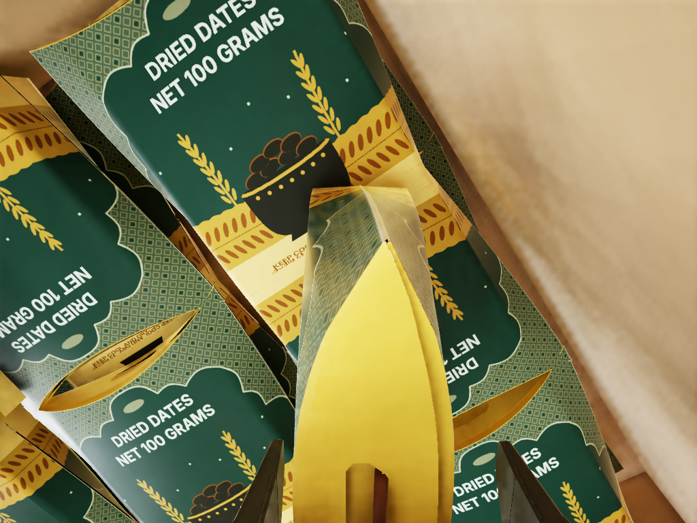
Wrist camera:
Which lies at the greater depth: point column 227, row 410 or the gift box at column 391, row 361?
point column 227, row 410
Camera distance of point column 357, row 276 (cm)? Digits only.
7.8
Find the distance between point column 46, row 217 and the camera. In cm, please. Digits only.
22.0
